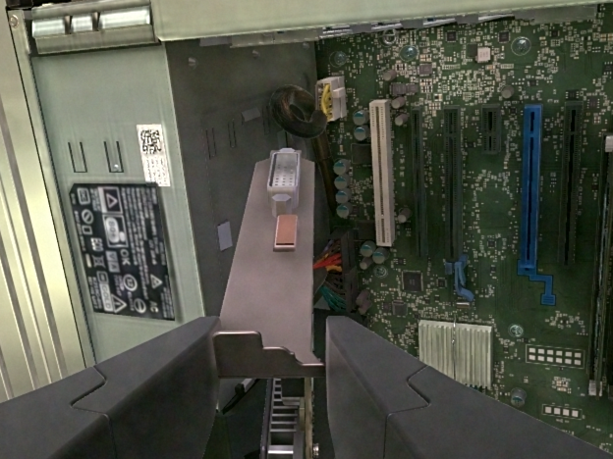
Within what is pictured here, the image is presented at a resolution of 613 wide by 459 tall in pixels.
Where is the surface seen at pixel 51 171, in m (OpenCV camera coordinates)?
(-0.112, -0.026, 0.275)

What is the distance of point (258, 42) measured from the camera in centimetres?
26.3

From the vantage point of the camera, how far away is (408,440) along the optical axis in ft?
0.199

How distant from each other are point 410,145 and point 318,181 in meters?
0.061

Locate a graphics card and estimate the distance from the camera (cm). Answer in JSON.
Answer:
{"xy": [280, 220], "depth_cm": 15.6}

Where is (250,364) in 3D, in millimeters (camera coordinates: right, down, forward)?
(-9, 23, 106)

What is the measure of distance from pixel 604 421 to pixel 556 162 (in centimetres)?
16.0

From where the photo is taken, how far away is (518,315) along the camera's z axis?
0.371m

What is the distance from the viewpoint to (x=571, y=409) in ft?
1.236

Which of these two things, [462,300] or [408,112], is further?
[462,300]

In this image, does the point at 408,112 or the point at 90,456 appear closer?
the point at 90,456

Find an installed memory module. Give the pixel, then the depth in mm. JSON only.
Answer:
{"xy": [602, 280], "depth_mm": 326}

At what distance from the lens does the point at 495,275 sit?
0.368 m

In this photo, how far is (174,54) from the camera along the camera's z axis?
24.2 cm

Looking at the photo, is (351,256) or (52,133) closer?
(52,133)

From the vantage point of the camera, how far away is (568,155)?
32.2 centimetres

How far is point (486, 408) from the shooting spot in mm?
69

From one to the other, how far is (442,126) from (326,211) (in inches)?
3.69

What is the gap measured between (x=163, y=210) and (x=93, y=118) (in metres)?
0.048
